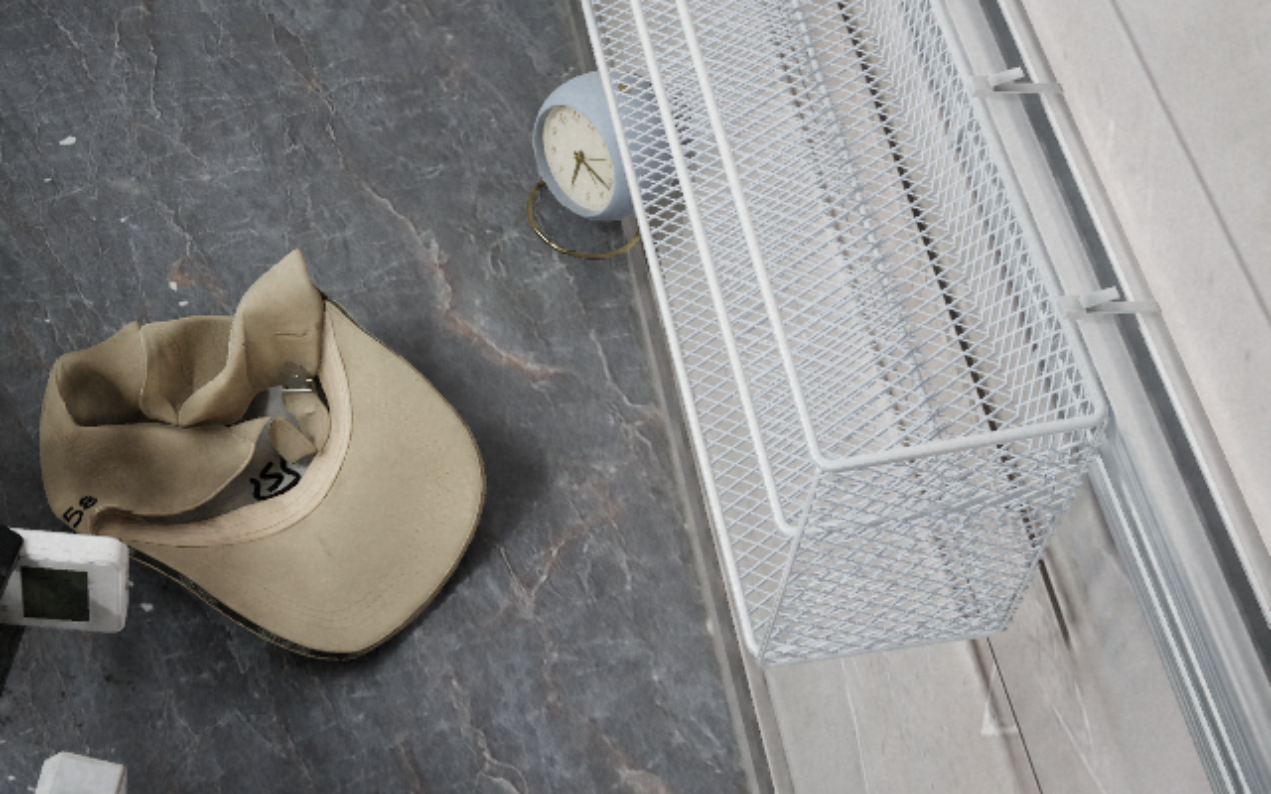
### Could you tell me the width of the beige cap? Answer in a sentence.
I'd estimate 217mm.

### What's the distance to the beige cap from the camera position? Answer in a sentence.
The beige cap sits about 1072mm away.

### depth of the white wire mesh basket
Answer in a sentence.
It's roughly 673mm from the lens.

